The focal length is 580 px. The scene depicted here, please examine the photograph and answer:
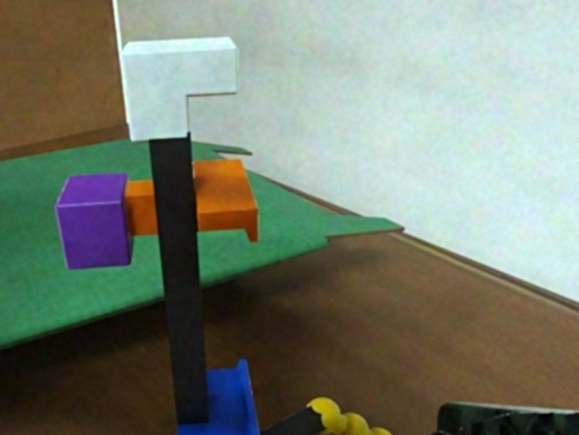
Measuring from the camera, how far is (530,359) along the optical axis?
1.095 ft

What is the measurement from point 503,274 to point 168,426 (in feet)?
0.863

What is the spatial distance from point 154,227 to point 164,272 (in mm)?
12

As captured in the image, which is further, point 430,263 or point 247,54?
point 247,54

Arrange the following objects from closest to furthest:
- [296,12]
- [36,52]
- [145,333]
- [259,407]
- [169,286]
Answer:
[169,286]
[259,407]
[145,333]
[296,12]
[36,52]

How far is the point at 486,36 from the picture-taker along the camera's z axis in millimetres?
394

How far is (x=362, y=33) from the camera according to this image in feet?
1.529

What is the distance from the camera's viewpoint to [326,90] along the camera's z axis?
50.9 centimetres

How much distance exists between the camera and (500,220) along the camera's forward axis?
41.8cm

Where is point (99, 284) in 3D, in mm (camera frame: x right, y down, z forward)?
(-88, 31, 257)

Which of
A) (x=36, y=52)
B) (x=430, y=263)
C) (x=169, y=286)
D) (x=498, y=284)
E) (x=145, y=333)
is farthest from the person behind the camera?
(x=36, y=52)

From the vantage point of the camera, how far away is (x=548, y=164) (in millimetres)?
385

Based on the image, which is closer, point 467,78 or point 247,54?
point 467,78

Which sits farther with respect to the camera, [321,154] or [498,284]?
[321,154]

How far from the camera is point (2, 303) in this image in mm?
240

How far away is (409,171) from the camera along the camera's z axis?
46.5 centimetres

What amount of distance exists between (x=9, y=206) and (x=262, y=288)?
173 mm

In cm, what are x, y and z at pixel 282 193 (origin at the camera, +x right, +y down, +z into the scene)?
(-0.5, -1.5, 38.0)

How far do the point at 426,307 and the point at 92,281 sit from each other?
218 mm

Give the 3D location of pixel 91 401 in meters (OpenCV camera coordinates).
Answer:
(-0.104, 0.097, 0.288)

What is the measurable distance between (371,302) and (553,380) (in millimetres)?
113

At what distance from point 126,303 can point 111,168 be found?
0.184m

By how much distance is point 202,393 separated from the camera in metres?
0.162
